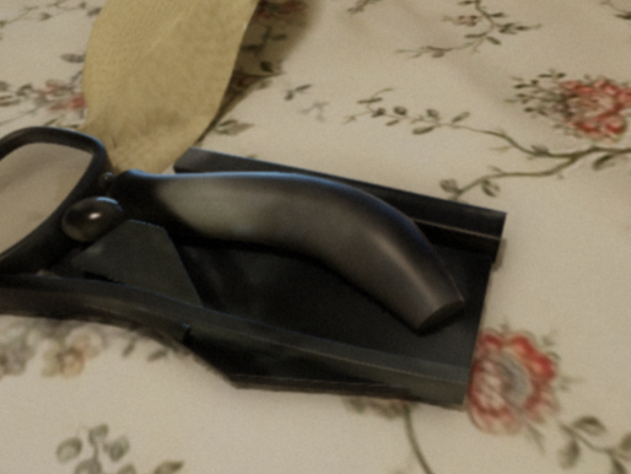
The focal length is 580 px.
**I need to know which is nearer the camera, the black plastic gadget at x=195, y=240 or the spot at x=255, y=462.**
spot at x=255, y=462

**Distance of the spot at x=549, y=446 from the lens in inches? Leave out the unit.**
4.4

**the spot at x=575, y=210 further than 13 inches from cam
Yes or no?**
No

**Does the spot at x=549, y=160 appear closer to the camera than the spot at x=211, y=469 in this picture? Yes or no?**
No

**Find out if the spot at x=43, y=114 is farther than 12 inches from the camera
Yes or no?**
No

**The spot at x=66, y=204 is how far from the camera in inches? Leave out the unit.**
6.0

